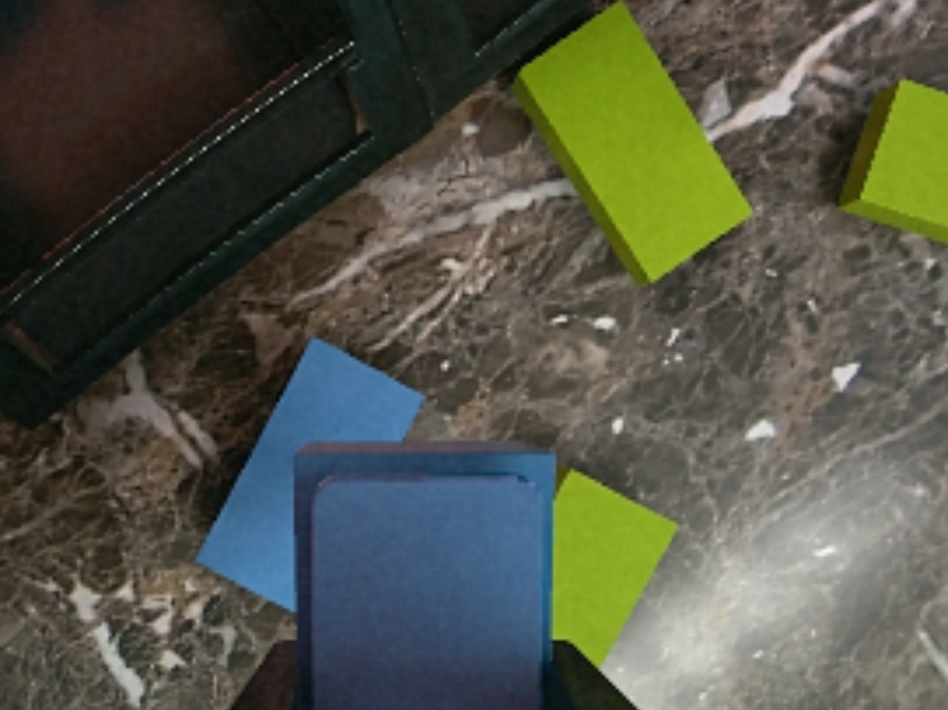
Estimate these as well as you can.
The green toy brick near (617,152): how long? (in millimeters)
63 mm
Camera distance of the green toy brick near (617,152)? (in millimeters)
182 mm
